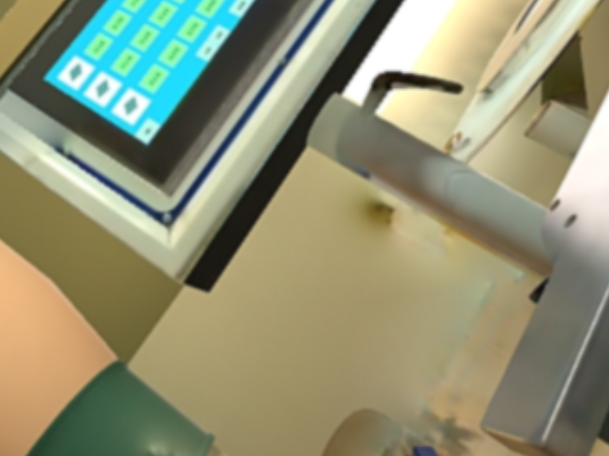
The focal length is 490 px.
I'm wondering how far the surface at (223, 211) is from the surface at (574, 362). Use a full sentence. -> The direct distance between the surface at (574, 362) and the surface at (223, 211) works out to 257mm.
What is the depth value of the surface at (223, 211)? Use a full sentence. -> Seen from the camera, the surface at (223, 211) lies at a depth of 408mm.
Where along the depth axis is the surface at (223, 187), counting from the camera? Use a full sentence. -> The depth of the surface at (223, 187) is 412mm.
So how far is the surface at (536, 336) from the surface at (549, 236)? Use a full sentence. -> Measured point to point, the surface at (536, 336) and the surface at (549, 236) are 87mm apart.
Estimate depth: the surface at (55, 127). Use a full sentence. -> Seen from the camera, the surface at (55, 127) lies at a depth of 432mm.
